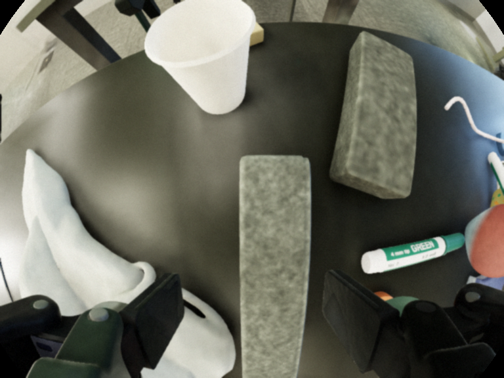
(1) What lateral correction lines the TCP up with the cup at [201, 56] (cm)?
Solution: Left: 3.5 cm.
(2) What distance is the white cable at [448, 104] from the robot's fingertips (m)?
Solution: 0.233 m.
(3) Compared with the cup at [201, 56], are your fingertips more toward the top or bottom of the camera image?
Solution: Bottom.
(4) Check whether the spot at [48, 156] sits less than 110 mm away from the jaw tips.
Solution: No.
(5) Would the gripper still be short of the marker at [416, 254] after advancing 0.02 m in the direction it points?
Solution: Yes.
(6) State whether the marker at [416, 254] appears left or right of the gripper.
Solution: Right.
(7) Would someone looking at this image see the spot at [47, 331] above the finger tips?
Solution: No.
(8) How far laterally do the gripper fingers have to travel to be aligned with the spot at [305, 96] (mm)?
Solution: Right: 41 mm.
